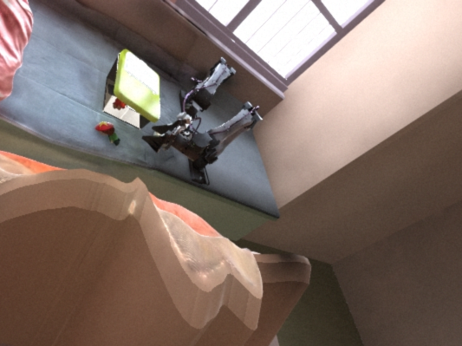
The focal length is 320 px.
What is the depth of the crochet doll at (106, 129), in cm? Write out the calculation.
Physical size ≈ 10.2 cm
Edge pixels: (99, 123), (120, 140)
Size in the image = √((120 - 99)² + (140 - 123)²) = 27 px
Distance = focal length · physical size / size in the image = 320 · 10.2 / 27 = 120.9 cm
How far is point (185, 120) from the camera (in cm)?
112.4
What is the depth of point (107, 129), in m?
1.20
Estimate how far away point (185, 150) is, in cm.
118.3
